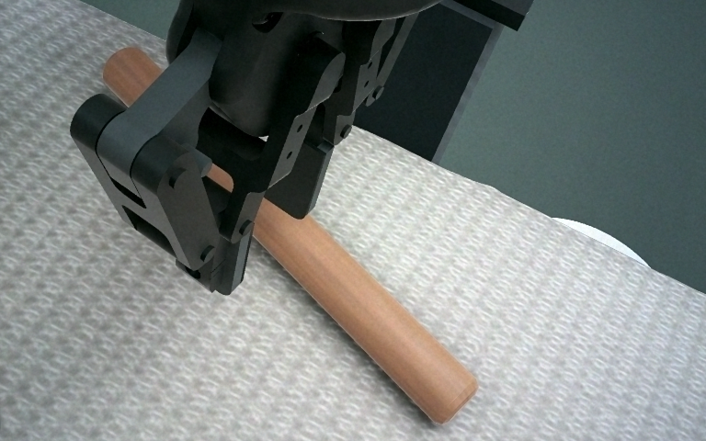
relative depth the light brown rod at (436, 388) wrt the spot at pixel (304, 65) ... 13 cm
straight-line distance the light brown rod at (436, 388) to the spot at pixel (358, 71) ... 15 cm
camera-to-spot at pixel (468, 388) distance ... 31 cm
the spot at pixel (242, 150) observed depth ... 21 cm
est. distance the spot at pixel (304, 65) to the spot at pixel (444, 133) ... 42 cm
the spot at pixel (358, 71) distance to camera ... 21 cm
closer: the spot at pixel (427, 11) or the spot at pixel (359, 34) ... the spot at pixel (359, 34)
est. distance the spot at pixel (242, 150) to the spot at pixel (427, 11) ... 35 cm
